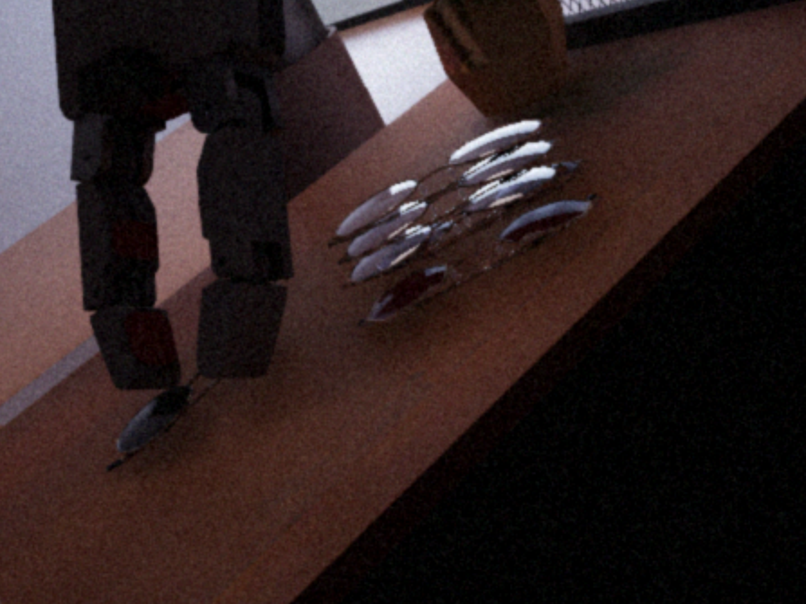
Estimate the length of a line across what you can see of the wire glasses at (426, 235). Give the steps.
Actual span ≈ 12.6 cm
Edges: (350, 276), (562, 164)
Apparent span = √((562 - 350)² + (276 - 164)²) = 240 px
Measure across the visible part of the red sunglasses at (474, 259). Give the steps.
Actual span ≈ 13.5 cm
Edges: (357, 323), (594, 194)
Apparent span = √((594 - 357)² + (323 - 194)²) = 270 px
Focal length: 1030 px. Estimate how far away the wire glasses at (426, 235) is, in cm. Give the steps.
Depth = focal length × actual span / apparent span = 1030 × 12.6 / 240 = 54.1 cm
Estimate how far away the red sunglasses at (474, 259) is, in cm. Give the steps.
Depth = focal length × actual span / apparent span = 1030 × 13.5 / 270 = 51.5 cm
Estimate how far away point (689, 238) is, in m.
0.460
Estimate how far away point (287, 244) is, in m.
0.516
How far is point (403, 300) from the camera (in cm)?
49.8
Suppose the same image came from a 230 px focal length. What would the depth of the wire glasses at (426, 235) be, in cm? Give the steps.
Depth = focal length × actual span / apparent span = 230 × 12.6 / 240 = 12.1 cm
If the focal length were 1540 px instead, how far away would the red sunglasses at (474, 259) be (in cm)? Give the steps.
Depth = focal length × actual span / apparent span = 1540 × 13.5 / 270 = 77.0 cm
